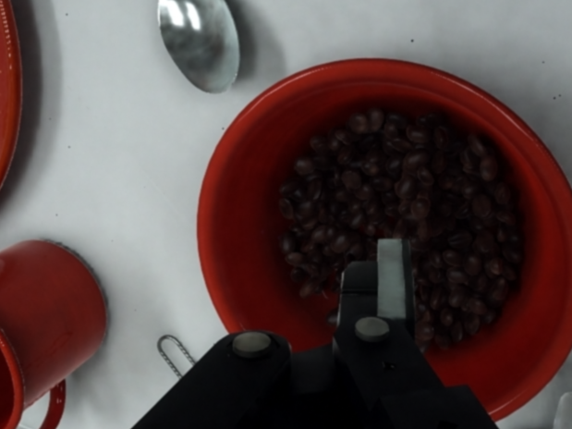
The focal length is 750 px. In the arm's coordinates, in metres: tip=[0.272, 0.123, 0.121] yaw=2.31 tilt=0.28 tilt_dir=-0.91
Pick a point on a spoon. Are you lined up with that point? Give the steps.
Spoon: pixel (203, 34)
Where the gripper would land: (546, 150)
Error right in the image ≈ -0.164 m
Error up in the image ≈ 0.026 m
Image right, in the arm's axes = (cos(yaw), sin(yaw)) = (cos(2.31), sin(2.31)) = (-0.674, 0.739)
Image up, in the arm's axes = (-sin(yaw), cos(yaw)) = (-0.739, -0.674)
Move = error right × image right + error up × image up = -0.164 × (-0.674, 0.739) + 0.026 × (-0.739, -0.674) = (0.091, -0.139) m
New position = tip + move = (0.272, 0.123) + (0.091, -0.139) = (0.363, -0.016) m
Length of the move = √(0.091² + (-0.139)²) = 0.166 m
Lined up (within 0.02 m)? 0.166 ≥ 0.02, so no
